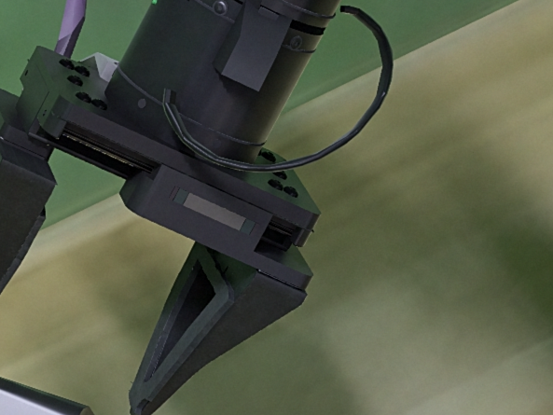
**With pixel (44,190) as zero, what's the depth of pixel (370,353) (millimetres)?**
229

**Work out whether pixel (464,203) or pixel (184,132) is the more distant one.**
pixel (464,203)

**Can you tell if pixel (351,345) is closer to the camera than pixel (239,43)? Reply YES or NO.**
NO.

